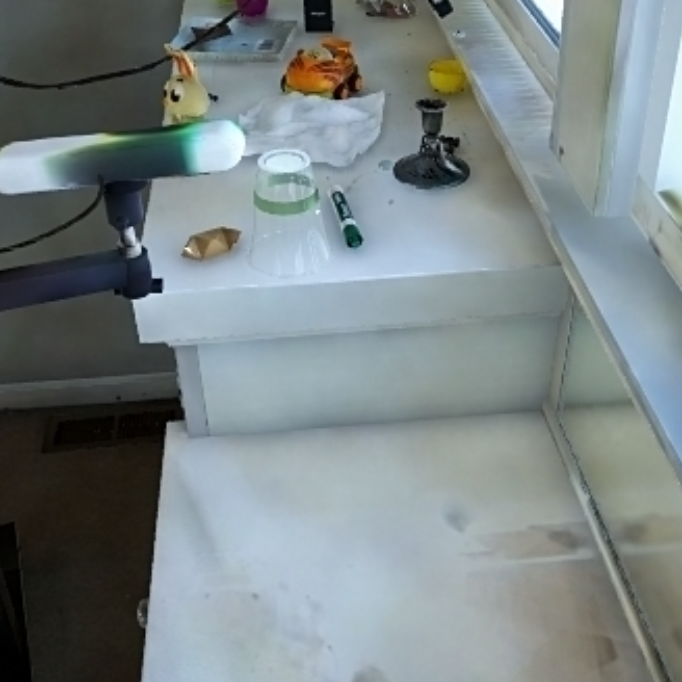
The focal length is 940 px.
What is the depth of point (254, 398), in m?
1.048
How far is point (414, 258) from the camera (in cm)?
98.9
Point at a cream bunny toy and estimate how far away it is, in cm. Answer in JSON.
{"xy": [186, 84], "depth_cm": 114.4}
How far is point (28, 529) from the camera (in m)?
2.061
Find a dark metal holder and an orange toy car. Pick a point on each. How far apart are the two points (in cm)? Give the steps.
Dark metal holder: pixel (412, 173), depth ≈ 112.8 cm
Orange toy car: pixel (342, 75), depth ≈ 131.8 cm
Gap in the image plane ≈ 18.6 cm
Depth gap = 131.8 − 112.8 = 19.0 cm
Distance = √(gap in the image plane² + depth gap²) = √(18.6² + 19.0²) = 26.6 cm
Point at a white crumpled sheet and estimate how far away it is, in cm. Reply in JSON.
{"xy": [325, 123], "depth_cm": 125.7}
